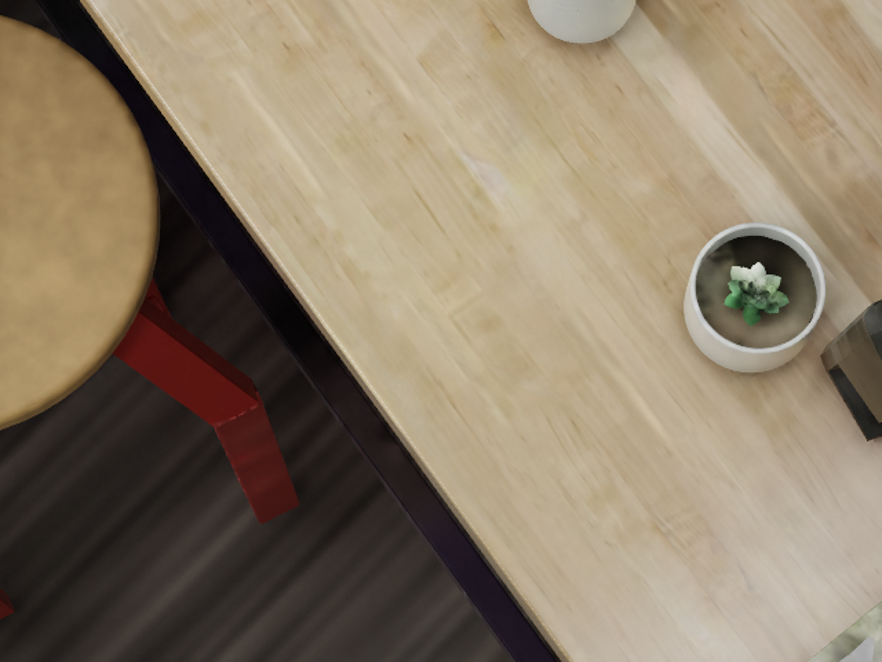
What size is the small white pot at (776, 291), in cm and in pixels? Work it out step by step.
True size ≈ 9.2 cm
Edge pixels: (719, 365), (786, 230)
Size in the image = sqrt((786 - 719)^2 + (365 - 230)^2) = 151 px
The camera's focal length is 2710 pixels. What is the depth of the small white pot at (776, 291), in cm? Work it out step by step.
Depth = focal length * true size / size in the image = 2710 * 9.2 / 151 = 165.1 cm
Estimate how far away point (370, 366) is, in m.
1.66
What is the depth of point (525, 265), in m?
1.68
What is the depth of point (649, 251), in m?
1.68
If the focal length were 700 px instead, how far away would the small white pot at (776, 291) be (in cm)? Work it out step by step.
Depth = focal length * true size / size in the image = 700 * 9.2 / 151 = 42.6 cm
